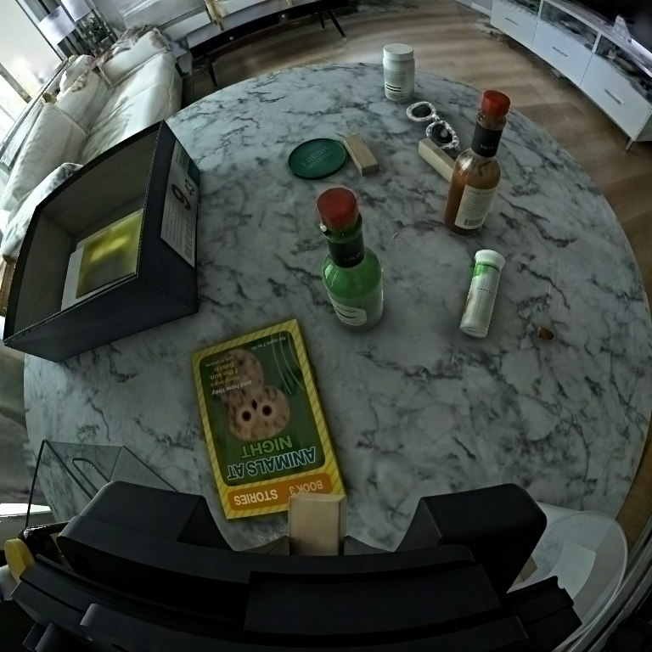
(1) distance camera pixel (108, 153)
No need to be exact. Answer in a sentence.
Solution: It's roughly 36 centimeters from the lens.
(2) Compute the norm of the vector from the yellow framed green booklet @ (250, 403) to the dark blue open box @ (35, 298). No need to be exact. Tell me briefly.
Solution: Approximately 42 centimeters.
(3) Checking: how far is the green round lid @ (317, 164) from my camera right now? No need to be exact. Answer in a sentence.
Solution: I'd estimate 41 centimeters.
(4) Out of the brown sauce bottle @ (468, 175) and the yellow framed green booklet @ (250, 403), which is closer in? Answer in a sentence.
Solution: The brown sauce bottle is closest.
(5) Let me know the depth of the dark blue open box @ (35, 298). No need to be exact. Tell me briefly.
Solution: 37 centimeters, roughly.
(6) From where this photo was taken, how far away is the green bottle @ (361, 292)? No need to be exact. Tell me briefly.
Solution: Looks like 24 centimeters.
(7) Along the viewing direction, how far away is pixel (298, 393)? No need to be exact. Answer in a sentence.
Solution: The camera is 31 centimeters from pixel (298, 393).
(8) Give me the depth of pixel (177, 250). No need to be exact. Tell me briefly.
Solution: Close to 34 centimeters.
